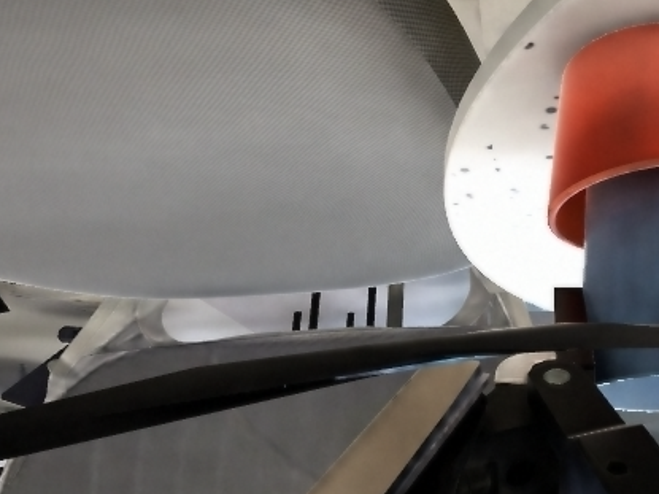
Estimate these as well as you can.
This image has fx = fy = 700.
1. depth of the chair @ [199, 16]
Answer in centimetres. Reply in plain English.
The chair @ [199, 16] sits 31.7 cm from the camera.
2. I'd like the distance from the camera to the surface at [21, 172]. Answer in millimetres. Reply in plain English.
Relative to the camera, the surface at [21, 172] sits at a depth of 470 mm.
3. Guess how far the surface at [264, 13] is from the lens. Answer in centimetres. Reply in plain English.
From where the picture was taken, the surface at [264, 13] is about 30.8 cm away.
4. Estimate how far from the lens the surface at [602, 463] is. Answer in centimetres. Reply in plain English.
The camera is separated from the surface at [602, 463] by 8.8 cm.
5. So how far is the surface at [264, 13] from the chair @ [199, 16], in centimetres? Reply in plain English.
distance from the surface at [264, 13] to the chair @ [199, 16] is roughly 2.8 cm
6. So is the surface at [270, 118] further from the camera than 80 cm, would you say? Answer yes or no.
no
